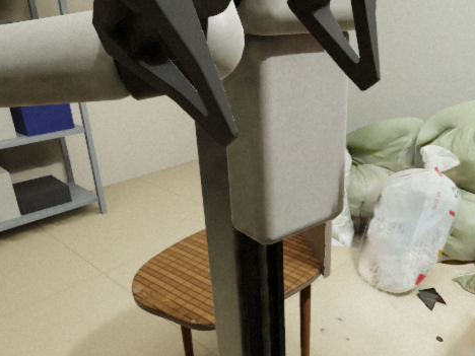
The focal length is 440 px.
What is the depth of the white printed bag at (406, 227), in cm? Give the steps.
Real size ≈ 69.0 cm
Edge pixels: (378, 287), (445, 149)
Size in the image = √((445 - 378)² + (287 - 149)²) = 153 px
Distance = focal length · real size / size in the image = 440 · 69.0 / 153 = 198.4 cm
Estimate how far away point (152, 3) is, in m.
0.163
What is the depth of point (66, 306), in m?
1.836
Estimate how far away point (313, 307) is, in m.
1.809
